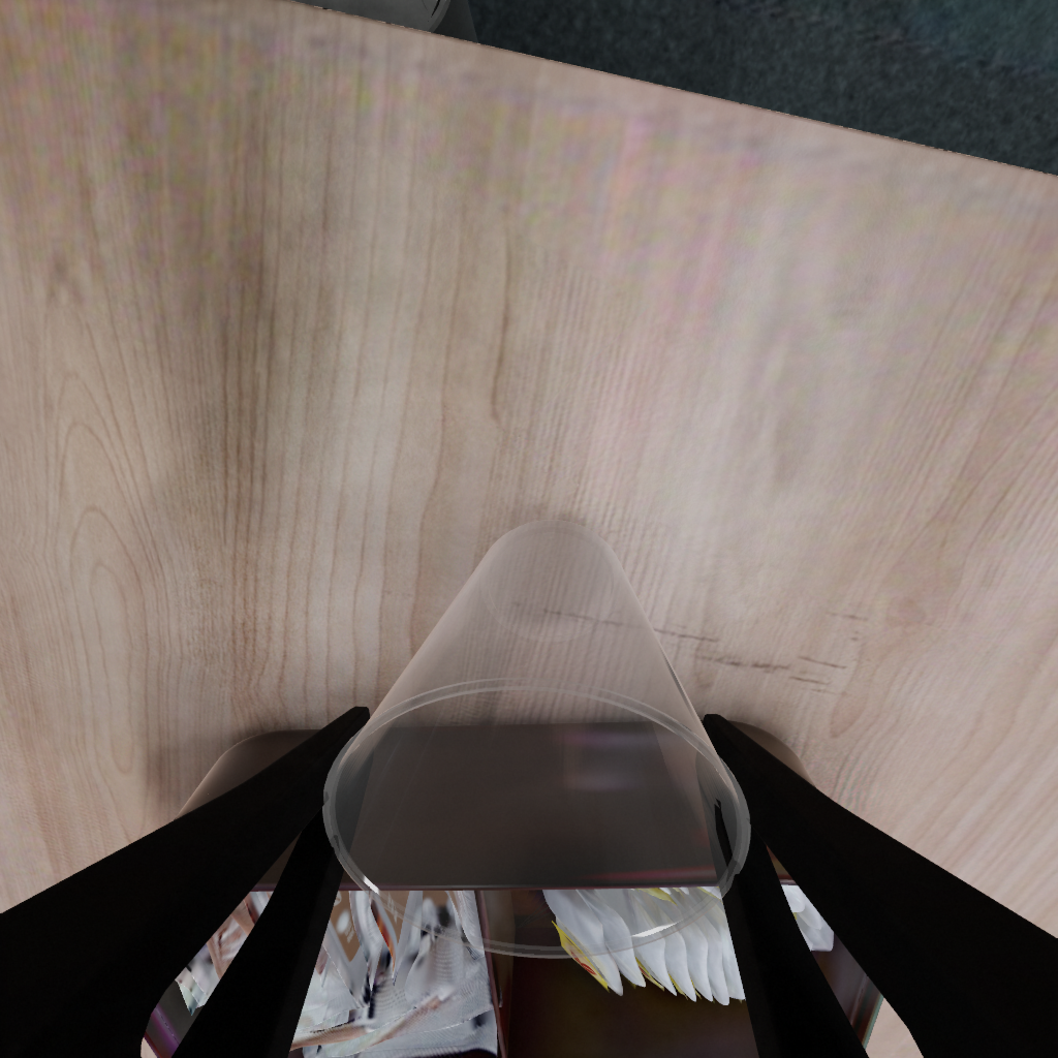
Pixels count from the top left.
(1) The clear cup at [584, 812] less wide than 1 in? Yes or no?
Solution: No
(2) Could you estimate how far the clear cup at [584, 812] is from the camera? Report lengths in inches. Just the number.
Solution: 5.0
